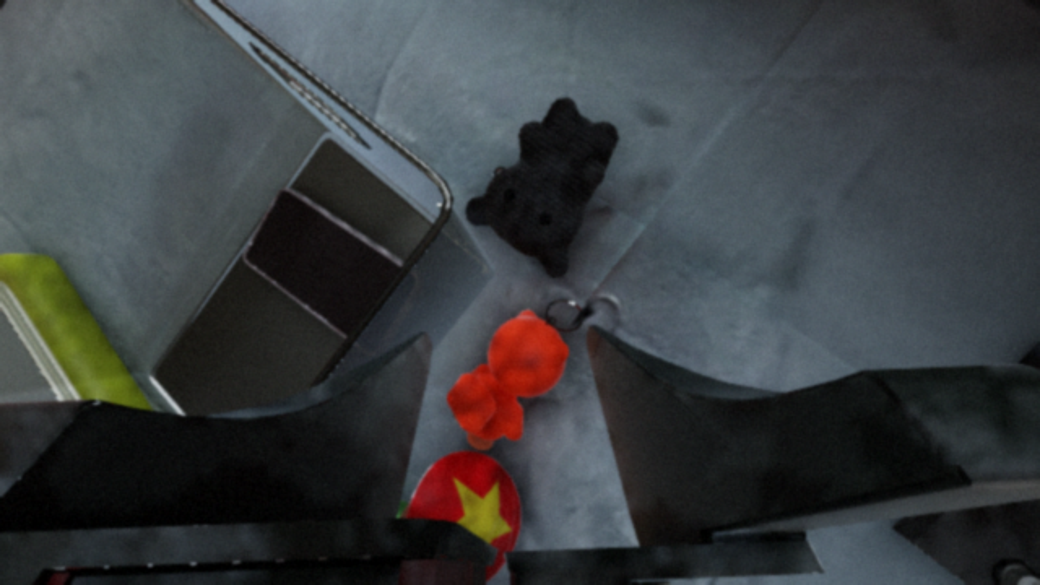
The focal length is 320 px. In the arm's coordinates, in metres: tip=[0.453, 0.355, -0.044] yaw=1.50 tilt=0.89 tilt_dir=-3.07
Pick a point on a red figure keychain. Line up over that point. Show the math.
Red figure keychain: pixel (517, 350)
Where the gripper would land: (526, 317)
Error right in the image: about -0.003 m
Error up in the image: about -0.017 m
Image right, in the arm's axes = (cos(yaw), sin(yaw)) = (cos(1.50), sin(1.50)) = (0.071, 0.997)
Image up, in the arm's axes = (-sin(yaw), cos(yaw)) = (-0.997, 0.071)
Move = error right * image right + error up * image up = -0.003 * (0.071, 0.997) + (-0.017) * (-0.997, 0.071) = (0.017, -0.004) m
Goal = tip + move = (0.453, 0.355) + (0.017, -0.004) = (0.470, 0.351) m
Distance to move = sqrt(0.017^2 + (-0.004)^2) = 0.017 m
Lined up to begin with (within 0.02 m)? 0.017 < 0.02, so yes
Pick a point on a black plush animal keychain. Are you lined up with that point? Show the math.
Black plush animal keychain: pixel (576, 148)
Where the gripper would land: (526, 317)
Error right in the image: about 0.034 m
Error up in the image: about 0.087 m
Image right, in the arm's axes = (cos(yaw), sin(yaw)) = (cos(1.50), sin(1.50)) = (0.071, 0.997)
Image up, in the arm's axes = (-sin(yaw), cos(yaw)) = (-0.997, 0.071)
Move = error right * image right + error up * image up = 0.034 * (0.071, 0.997) + 0.087 * (-0.997, 0.071) = (-0.084, 0.040) m
Goal = tip + move = (0.453, 0.355) + (-0.084, 0.040) = (0.369, 0.395) m
Distance to move = sqrt((-0.084)^2 + 0.040^2) = 0.093 m
Lined up (within 0.02 m)? 0.093 >= 0.02, so no
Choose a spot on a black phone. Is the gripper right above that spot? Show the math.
Black phone: pixel (293, 262)
Where the gripper would land: (526, 317)
Error right in the image: about -0.176 m
Error up in the image: about 0.045 m
Image right, in the arm's axes = (cos(yaw), sin(yaw)) = (cos(1.50), sin(1.50)) = (0.071, 0.997)
Image up, in the arm's axes = (-sin(yaw), cos(yaw)) = (-0.997, 0.071)
Move = error right * image right + error up * image up = -0.176 * (0.071, 0.997) + 0.045 * (-0.997, 0.071) = (-0.057, -0.172) m
Goal = tip + move = (0.453, 0.355) + (-0.057, -0.172) = (0.396, 0.183) m
Distance to move = sqrt((-0.057)^2 + (-0.172)^2) = 0.181 m
Lined up (within 0.02 m)? 0.181 >= 0.02, so no
